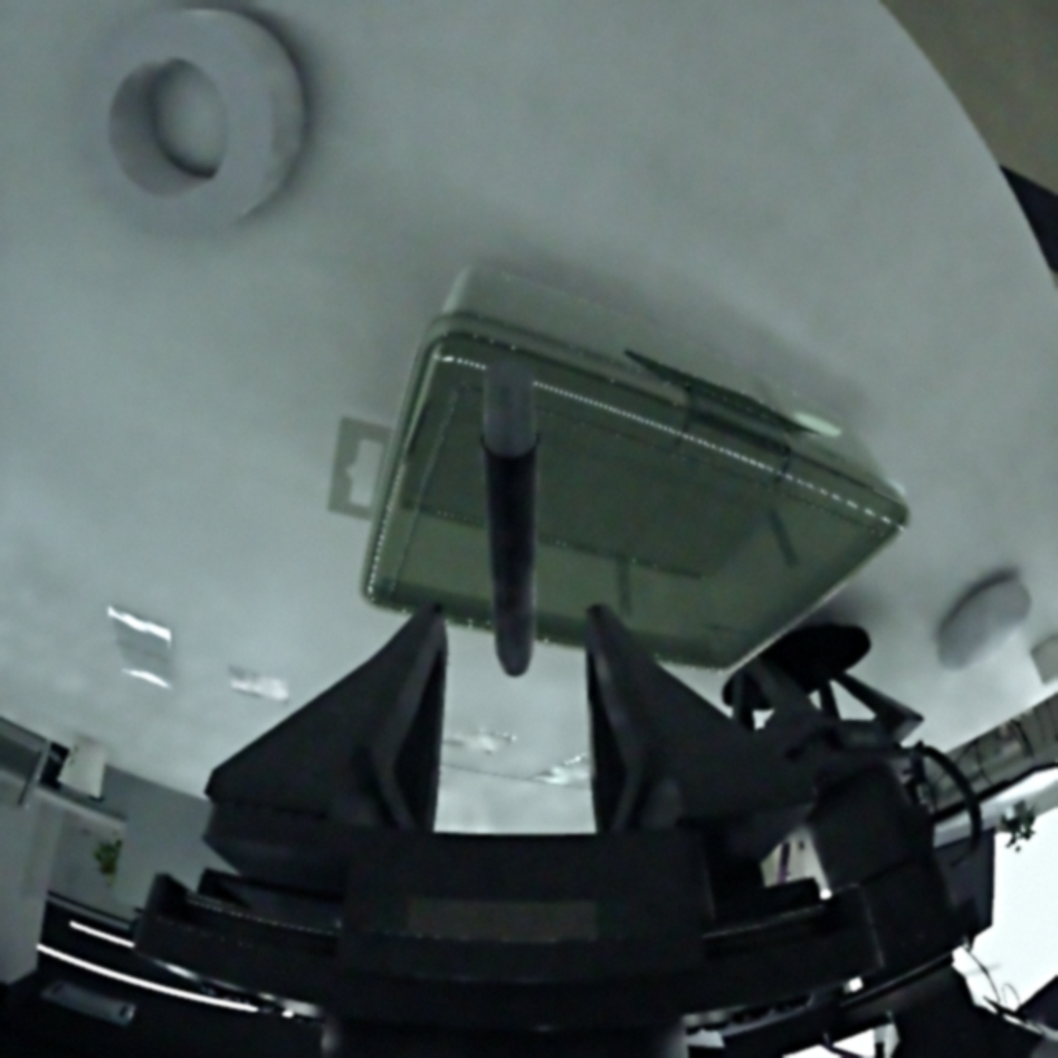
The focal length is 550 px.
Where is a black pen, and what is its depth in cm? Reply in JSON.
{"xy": [514, 488], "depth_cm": 12.2}
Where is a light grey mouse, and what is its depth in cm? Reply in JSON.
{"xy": [989, 629], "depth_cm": 26.8}
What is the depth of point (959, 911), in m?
0.152
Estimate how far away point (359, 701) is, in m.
0.090
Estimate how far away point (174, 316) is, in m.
0.155
